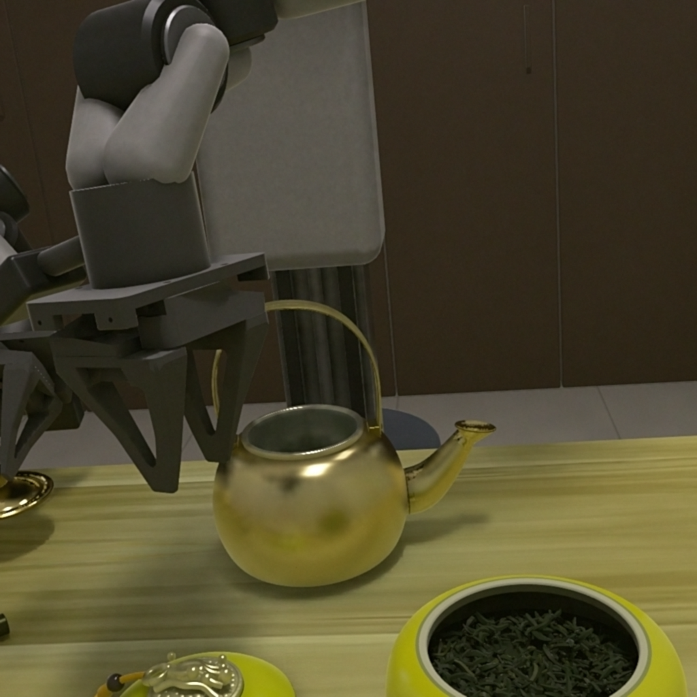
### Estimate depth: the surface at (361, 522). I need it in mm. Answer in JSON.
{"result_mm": 571}

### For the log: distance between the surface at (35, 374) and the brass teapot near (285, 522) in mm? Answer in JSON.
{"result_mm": 238}

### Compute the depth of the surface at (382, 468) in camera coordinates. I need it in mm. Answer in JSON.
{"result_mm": 587}

